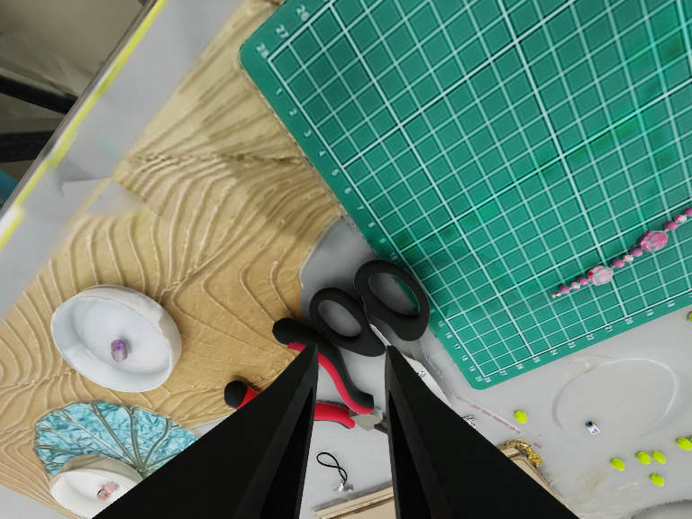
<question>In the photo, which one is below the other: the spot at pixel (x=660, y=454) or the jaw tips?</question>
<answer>The spot at pixel (x=660, y=454) appears below the jaw tips in the photo.</answer>
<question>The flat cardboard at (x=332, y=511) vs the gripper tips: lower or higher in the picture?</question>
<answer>In the picture, the flat cardboard at (x=332, y=511) appears lower than the gripper tips.</answer>
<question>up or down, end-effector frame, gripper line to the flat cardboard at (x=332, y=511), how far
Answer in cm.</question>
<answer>The flat cardboard at (x=332, y=511) is 22.2 centimeters down.</answer>
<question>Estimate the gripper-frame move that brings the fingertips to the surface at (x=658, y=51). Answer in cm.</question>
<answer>The TCP reaches the surface at (x=658, y=51) after a tool-frame translation of 11.2 centimeters right, 10.1 centimeters up and 5.5 centimeters forward.</answer>
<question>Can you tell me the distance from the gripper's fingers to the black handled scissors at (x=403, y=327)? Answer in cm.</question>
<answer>Distance is 6.0 centimeters.</answer>
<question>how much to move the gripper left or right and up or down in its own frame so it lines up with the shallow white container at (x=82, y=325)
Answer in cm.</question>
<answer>Shift 16.2 centimeters left and 3.5 centimeters down.</answer>
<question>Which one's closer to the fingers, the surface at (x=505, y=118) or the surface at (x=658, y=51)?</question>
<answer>The answer is the surface at (x=505, y=118).</answer>
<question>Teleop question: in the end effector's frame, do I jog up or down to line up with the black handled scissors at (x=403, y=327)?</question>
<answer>The gripper should go down.</answer>
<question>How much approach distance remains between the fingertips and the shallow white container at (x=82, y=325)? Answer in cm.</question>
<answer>5.6 centimeters along the approach axis.</answer>
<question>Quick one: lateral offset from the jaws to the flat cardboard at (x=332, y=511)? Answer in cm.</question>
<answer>Close to 1.5 centimeters left.</answer>
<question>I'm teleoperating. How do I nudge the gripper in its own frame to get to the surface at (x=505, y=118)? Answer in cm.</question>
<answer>Move 6.1 centimeters right, 7.8 centimeters up and 5.5 centimeters forward.</answer>
